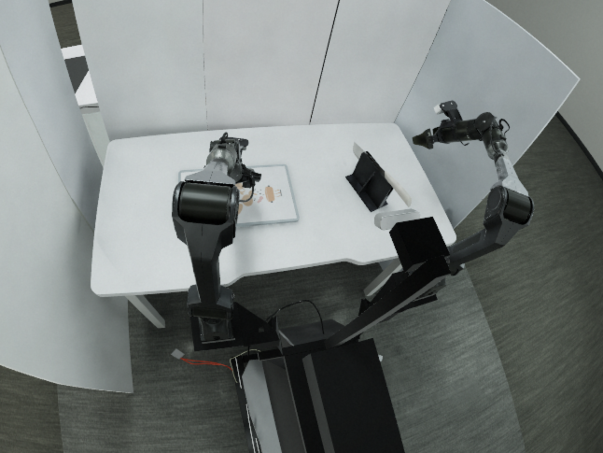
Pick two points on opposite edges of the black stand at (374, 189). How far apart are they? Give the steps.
Physical size ≈ 17.7 cm
Edge pixels: (356, 163), (386, 205)
Apparent size = √((386 − 356)² + (205 − 163)²) = 52 px
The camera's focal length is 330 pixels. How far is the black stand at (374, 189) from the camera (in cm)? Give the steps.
Depth = focal length × physical size ÷ apparent size = 330 × 17.7 ÷ 52 = 112.3 cm
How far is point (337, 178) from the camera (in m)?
1.116
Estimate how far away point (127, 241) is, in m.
0.872
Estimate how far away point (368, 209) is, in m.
1.055
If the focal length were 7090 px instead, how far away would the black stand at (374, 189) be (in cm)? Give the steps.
Depth = focal length × physical size ÷ apparent size = 7090 × 17.7 ÷ 52 = 2413.3 cm
